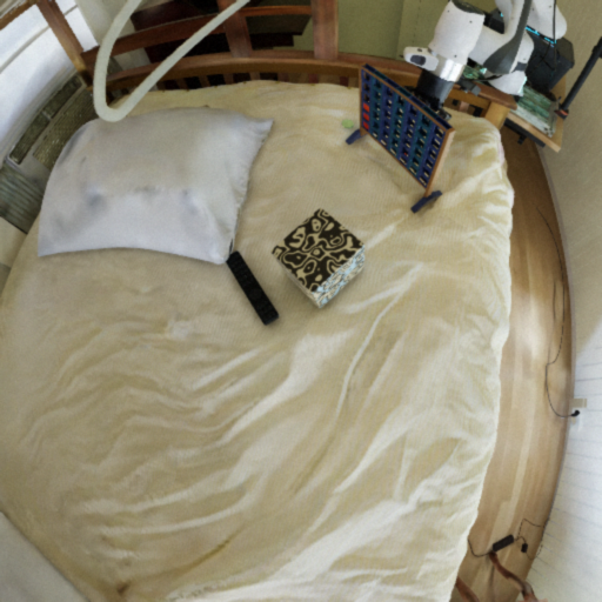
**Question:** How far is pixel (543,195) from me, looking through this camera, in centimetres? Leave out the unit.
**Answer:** 153.4

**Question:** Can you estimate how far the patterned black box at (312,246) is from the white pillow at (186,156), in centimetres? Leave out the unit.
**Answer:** 33.7

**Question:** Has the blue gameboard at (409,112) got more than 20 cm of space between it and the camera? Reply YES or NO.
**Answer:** YES

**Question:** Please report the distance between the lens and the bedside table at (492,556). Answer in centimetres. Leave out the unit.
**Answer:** 91.6

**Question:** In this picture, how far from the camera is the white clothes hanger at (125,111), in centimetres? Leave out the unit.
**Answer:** 16.5

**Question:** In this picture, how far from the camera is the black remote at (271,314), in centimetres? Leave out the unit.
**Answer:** 58.3

